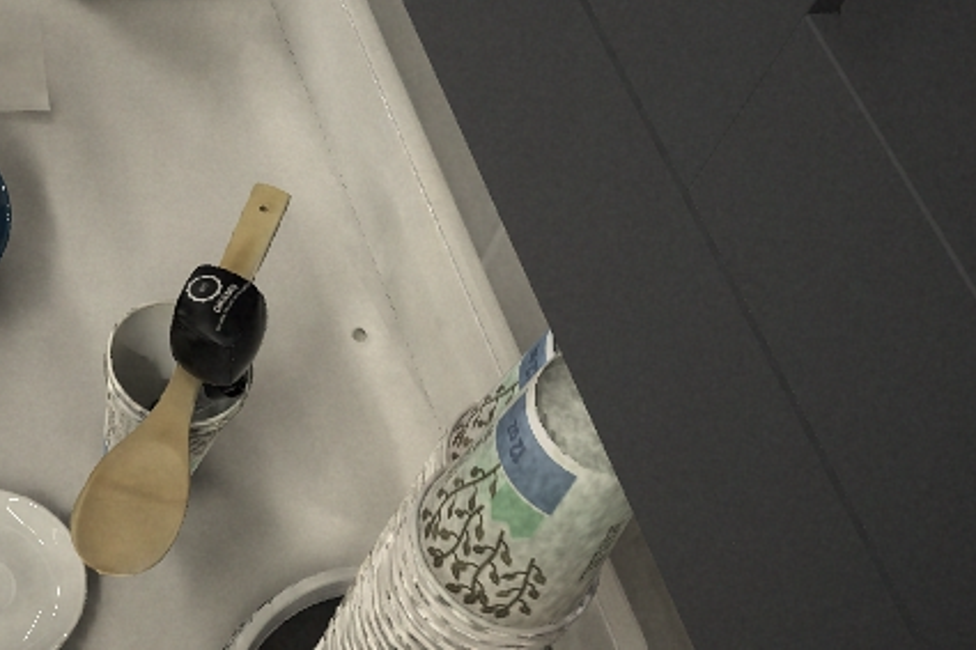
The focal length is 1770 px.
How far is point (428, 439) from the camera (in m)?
1.209
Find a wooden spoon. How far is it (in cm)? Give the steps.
Pixel: (134, 501)
Endpoints: (111, 450), (187, 501)
Apparent size = √((187 - 111)² + (501 - 450)²) = 92 px
Physical size ≈ 5.2 cm
Depth = focal length × physical size / apparent size = 1770 × 5.2 / 92 = 100.0 cm
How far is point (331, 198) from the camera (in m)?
1.317
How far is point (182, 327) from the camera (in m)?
1.011
